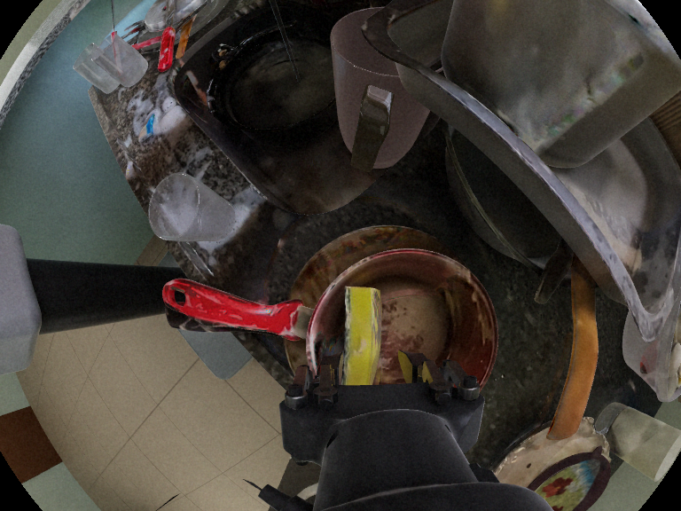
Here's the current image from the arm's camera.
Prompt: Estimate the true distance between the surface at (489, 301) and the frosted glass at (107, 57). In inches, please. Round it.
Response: 26 inches

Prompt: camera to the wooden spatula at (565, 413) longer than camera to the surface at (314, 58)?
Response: no

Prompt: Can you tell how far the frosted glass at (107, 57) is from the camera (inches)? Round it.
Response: 10 inches

